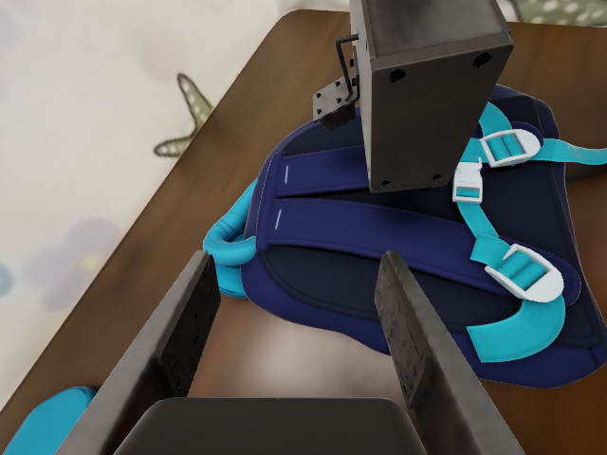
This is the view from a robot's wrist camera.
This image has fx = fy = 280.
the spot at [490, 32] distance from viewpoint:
90mm
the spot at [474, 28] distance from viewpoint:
92mm
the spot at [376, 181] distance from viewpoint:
156mm
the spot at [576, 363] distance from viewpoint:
180mm
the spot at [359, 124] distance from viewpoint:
301mm
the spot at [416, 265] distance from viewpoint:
216mm
